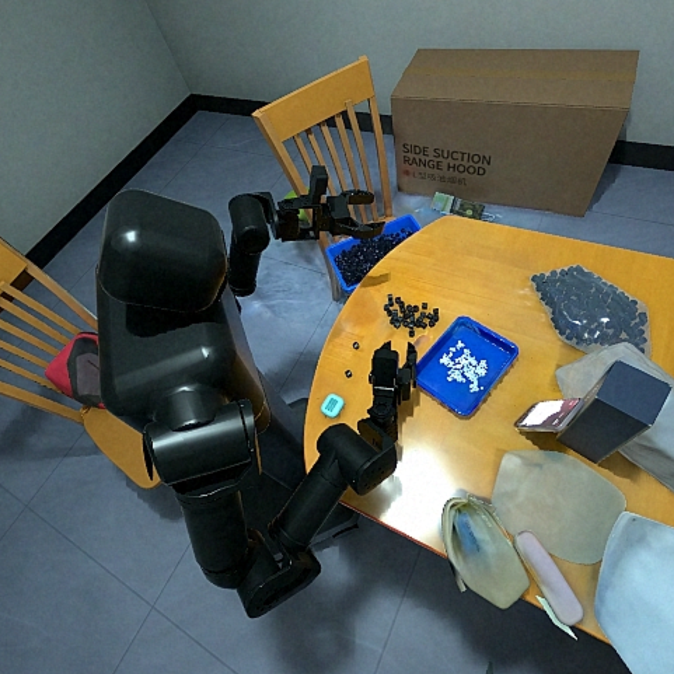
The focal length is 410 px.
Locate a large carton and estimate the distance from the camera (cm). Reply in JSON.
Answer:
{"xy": [551, 129], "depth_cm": 173.1}

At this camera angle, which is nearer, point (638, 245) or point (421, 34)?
point (638, 245)

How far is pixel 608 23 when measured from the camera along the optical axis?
1.71 metres

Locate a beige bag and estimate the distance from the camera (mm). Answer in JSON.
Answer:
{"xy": [481, 545], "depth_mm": 732}

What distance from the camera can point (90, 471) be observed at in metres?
1.84

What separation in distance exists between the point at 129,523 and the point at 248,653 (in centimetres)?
70.2

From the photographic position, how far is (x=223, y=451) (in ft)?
1.76

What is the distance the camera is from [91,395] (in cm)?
139.7

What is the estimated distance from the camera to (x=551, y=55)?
1.81 meters

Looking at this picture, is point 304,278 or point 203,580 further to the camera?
point 304,278

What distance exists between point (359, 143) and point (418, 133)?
0.73m

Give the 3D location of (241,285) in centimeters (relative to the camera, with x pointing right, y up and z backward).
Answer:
(-23.9, 13.2, -101.9)

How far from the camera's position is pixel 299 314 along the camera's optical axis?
2063 millimetres

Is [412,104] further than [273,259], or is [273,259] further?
[273,259]

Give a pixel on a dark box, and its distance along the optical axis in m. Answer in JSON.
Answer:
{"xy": [613, 404], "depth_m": 0.629}

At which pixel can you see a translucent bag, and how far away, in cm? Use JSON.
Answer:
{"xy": [569, 489], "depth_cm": 76.9}

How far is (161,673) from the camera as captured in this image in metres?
1.41

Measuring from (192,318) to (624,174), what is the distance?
2.44m

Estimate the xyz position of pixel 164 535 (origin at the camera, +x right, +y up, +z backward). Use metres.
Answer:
(-0.689, -0.791, -1.636)

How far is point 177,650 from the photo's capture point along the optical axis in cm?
142.9

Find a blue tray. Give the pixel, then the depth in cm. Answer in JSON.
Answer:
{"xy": [481, 345], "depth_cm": 97.4}

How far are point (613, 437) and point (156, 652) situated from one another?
1.62 metres
